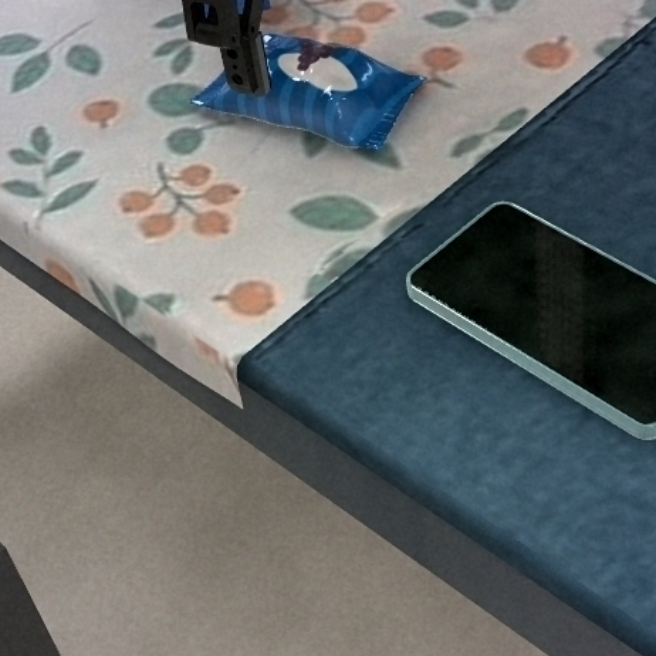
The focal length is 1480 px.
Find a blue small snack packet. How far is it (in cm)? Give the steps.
Pixel: (321, 84)
Endpoints: (297, 129), (321, 42)
Apparent size = √((321 - 297)² + (129 - 42)²) = 90 px
Physical size ≈ 5.1 cm
Distance = focal length · physical size / apparent size = 1480 · 5.1 / 90 = 83.9 cm
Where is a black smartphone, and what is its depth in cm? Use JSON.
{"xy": [517, 269], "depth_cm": 72.2}
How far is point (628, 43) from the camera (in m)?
0.843
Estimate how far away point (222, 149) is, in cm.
82.2
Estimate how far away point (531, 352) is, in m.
0.686
